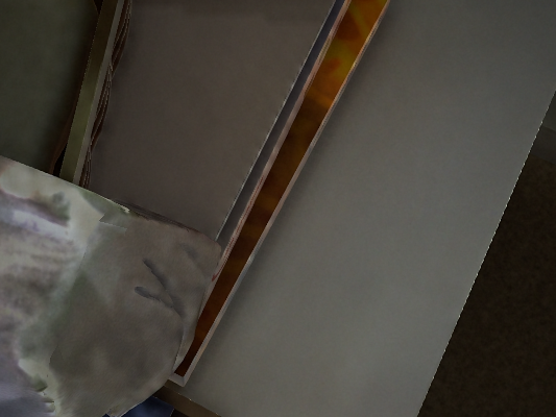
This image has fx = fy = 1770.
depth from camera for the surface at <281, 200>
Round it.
Around 46 in.
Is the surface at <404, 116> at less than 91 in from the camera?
yes
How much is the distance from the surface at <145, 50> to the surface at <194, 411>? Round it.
About 9 in.
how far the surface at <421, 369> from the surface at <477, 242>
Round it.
Just about 4 in.
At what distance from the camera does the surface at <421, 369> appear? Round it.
Somewhere near 46 in.
